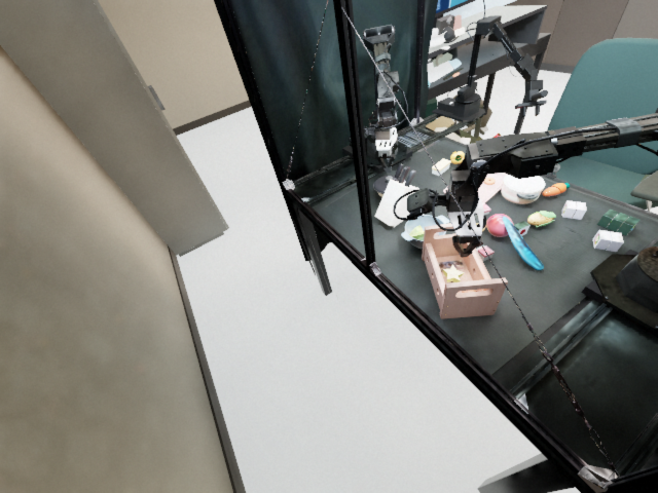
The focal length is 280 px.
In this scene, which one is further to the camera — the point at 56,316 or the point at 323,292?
the point at 323,292

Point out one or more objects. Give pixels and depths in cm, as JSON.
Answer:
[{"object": "wooden toolbox", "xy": [491, 290], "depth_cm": 62.1}, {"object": "white round pot", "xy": [510, 193], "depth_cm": 92.1}, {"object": "long blue toy", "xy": [525, 252], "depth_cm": 75.9}]

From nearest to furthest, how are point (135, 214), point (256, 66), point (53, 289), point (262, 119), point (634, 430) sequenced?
1. point (634, 430)
2. point (53, 289)
3. point (256, 66)
4. point (262, 119)
5. point (135, 214)

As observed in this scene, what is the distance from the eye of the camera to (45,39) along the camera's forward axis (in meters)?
1.29

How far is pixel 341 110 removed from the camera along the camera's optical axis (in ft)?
4.06

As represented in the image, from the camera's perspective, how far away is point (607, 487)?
1.396 feet

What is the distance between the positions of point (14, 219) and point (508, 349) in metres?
1.29

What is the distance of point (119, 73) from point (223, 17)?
3.436ft

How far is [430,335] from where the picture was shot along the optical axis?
682 millimetres

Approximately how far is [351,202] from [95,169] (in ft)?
4.96

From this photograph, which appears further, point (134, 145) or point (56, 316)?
point (134, 145)

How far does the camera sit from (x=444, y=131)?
1.31 m

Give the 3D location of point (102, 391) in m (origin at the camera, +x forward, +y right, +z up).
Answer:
(0.717, -0.577, -0.370)

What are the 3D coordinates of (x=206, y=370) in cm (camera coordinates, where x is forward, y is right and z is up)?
(147.7, -64.4, -64.9)

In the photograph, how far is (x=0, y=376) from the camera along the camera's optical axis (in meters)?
0.51

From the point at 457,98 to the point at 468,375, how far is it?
126.6cm

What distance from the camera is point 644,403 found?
0.52m

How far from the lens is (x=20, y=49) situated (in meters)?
1.26
